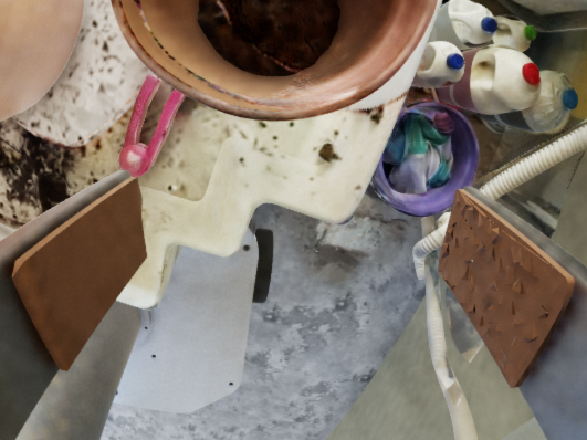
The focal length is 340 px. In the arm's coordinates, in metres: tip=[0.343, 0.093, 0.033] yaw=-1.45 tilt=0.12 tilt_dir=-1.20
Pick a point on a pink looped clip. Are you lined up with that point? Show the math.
Pink looped clip: at (140, 155)
Going straight down, the gripper lands at: (273, 151)
Offset right in the picture ~ -0.075 m
Offset up in the picture ~ 0.000 m
Picture right, in the arm's axes = (cos(yaw), sin(yaw)) = (cos(-1.45), sin(-1.45)) = (0.121, -0.993)
Picture up, in the arm's axes = (-sin(yaw), cos(yaw)) = (0.993, 0.121)
Move = offset right * picture right + offset up * picture up = -0.075 * (0.121, -0.993) + 0.000 * (0.993, 0.121) = (-0.009, 0.074) m
New position = tip + move = (0.343, 0.093) + (-0.009, 0.074) = (0.334, 0.167) m
Length of the move = sqrt((-0.009)**2 + 0.074**2) = 0.075 m
Lined up (within 0.02 m)? 0.075 >= 0.02, so no
